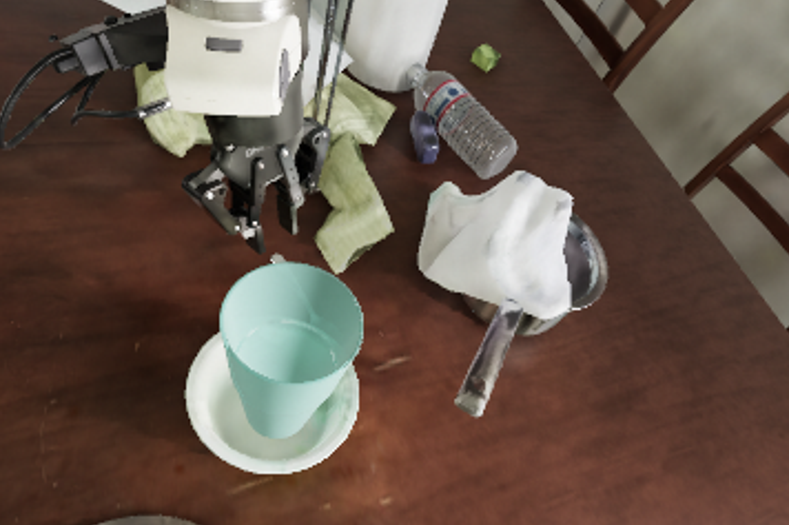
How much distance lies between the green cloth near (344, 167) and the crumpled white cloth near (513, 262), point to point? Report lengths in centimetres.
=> 21.9 cm
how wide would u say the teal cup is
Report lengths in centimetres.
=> 8.8 cm
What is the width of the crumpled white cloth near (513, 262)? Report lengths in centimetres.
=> 14.3 cm
